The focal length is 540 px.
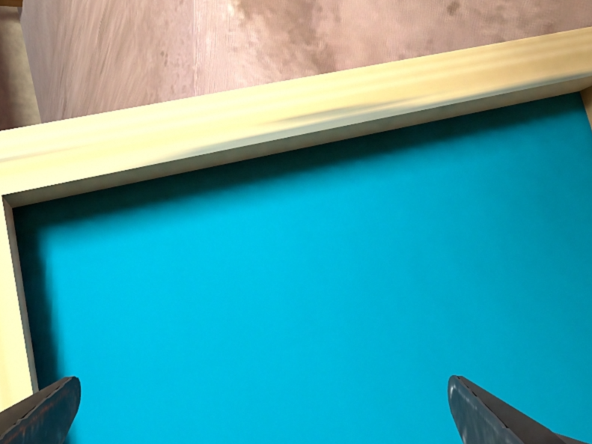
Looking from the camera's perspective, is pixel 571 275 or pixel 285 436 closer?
pixel 285 436

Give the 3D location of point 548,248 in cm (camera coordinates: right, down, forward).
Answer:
(15.4, 1.6, 33.5)

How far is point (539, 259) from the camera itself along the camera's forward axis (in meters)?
0.33

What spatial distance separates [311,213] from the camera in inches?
12.04

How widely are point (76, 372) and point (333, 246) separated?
0.486 ft

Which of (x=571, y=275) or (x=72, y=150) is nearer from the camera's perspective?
(x=72, y=150)

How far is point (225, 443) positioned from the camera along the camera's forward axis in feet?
0.91

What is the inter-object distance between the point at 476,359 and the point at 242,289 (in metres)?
0.14

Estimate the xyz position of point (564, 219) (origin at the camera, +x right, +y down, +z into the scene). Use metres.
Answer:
(0.167, -0.001, 0.341)

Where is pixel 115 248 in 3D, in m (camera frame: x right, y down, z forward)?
(-0.094, 0.014, 0.280)

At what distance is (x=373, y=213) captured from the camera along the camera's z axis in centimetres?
31.4

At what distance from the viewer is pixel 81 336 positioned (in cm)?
27.0

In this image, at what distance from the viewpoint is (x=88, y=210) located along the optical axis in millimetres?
280

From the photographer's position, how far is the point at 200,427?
27.6cm

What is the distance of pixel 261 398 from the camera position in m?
0.28

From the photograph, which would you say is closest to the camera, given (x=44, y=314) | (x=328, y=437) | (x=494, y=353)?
(x=44, y=314)

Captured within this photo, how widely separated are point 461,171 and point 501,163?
2.8 cm

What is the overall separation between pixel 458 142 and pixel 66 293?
0.24 meters

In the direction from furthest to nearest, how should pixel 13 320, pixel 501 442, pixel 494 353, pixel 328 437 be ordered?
pixel 494 353
pixel 328 437
pixel 13 320
pixel 501 442

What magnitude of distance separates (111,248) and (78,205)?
0.03m

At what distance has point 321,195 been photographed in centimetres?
30.9

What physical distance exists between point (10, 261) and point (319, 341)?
0.520ft

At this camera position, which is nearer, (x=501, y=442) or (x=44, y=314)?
(x=501, y=442)
